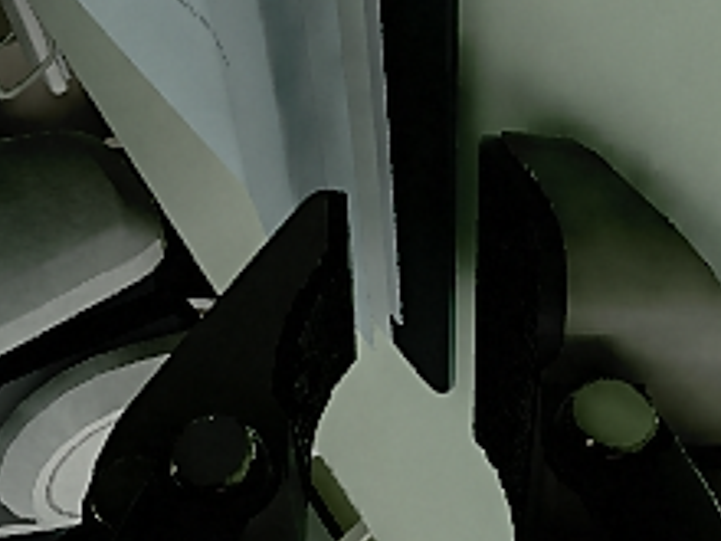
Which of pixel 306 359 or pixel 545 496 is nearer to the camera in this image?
pixel 545 496

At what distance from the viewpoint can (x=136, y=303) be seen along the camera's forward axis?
0.55m

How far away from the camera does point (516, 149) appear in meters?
0.10

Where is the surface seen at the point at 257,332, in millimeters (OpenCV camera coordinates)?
(-12, 7, 105)

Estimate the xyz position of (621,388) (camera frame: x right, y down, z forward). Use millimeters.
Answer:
(23, 10, 80)

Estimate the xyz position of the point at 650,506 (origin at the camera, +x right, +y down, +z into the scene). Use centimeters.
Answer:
(2.3, 1.8, 7.2)

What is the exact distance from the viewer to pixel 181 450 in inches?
3.35

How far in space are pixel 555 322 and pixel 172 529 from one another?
0.128 ft

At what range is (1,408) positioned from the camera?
51.4 centimetres

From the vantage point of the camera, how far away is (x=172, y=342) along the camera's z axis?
1.797 ft

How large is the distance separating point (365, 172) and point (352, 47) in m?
0.03

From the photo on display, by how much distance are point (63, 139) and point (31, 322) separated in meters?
0.14

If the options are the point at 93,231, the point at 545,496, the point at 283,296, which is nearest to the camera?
the point at 545,496

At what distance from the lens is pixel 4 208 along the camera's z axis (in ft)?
1.70

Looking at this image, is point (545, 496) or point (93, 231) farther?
point (93, 231)

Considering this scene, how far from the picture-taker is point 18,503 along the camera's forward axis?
1.776ft

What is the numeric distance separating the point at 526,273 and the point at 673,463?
0.03m

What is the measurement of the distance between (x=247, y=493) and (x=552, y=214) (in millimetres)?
39

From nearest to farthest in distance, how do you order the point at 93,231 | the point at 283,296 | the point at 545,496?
the point at 545,496, the point at 283,296, the point at 93,231

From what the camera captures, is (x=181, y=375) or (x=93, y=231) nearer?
(x=181, y=375)

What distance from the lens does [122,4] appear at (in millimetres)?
231

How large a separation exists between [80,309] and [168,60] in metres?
0.33

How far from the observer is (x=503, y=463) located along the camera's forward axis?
130mm
